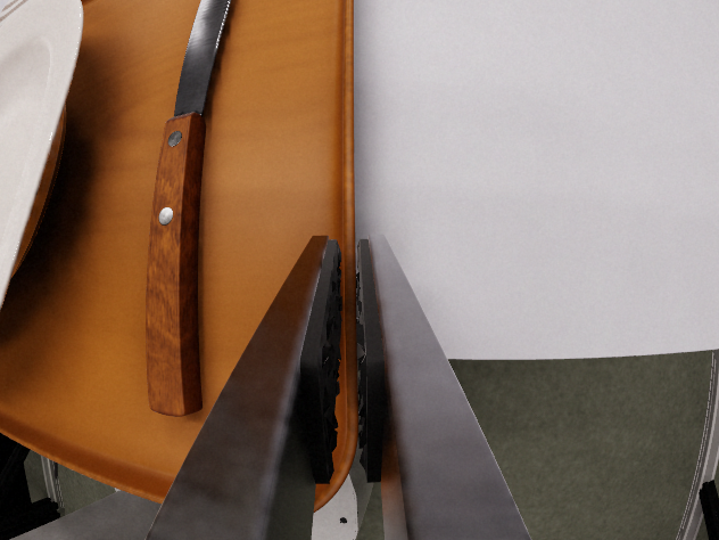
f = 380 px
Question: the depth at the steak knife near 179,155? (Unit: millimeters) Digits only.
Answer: 107

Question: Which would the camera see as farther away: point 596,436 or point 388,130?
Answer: point 596,436

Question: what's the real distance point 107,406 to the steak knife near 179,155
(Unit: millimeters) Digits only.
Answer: 95

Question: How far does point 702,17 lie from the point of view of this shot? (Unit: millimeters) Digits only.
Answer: 101

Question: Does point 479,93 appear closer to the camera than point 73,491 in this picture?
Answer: Yep.

